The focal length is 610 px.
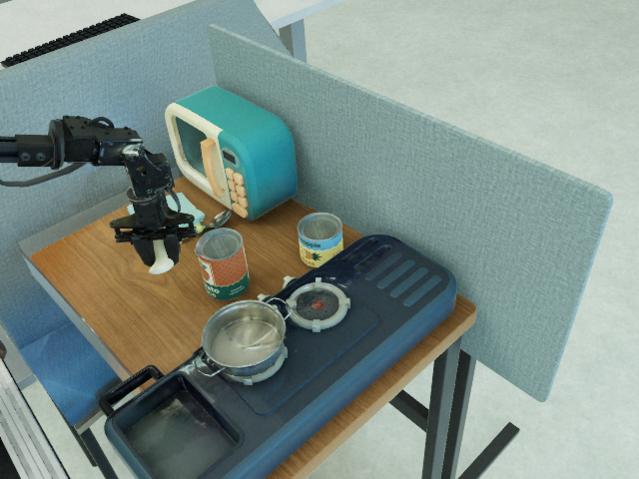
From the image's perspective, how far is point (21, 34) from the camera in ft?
5.270

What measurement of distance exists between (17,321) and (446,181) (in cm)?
78.9

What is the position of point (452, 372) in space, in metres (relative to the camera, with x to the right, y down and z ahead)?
(0.206, 0.206, 0.938)

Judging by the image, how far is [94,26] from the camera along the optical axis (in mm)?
1564

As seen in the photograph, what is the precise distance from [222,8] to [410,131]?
2.430 ft

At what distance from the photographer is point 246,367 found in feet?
2.245

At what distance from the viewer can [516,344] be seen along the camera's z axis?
0.831m

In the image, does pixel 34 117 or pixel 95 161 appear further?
pixel 34 117

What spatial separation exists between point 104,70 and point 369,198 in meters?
0.622

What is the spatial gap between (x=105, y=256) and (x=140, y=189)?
0.321 meters

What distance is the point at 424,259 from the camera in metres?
0.852

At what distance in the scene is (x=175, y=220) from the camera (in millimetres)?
734

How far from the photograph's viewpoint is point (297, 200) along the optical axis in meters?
1.080

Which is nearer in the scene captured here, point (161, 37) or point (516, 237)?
point (516, 237)

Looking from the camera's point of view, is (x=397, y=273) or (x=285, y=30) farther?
(x=285, y=30)

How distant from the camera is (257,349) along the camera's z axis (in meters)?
0.731

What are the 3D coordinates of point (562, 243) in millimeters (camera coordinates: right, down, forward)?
(275, 5, 685)
